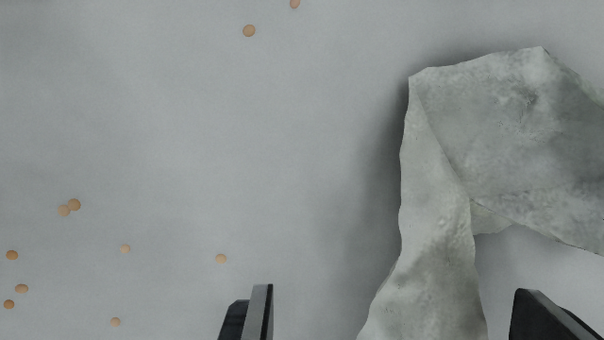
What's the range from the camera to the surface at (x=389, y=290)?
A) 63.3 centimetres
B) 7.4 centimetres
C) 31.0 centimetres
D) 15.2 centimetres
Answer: D)
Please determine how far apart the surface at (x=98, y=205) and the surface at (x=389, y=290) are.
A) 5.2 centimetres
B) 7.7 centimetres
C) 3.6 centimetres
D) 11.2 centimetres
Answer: D)
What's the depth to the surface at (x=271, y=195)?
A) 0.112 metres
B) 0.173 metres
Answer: B)
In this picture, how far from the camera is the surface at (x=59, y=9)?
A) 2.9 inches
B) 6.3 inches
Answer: B)
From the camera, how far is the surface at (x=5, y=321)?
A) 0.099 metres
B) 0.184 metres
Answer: B)
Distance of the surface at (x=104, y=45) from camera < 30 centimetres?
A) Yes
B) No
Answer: A)
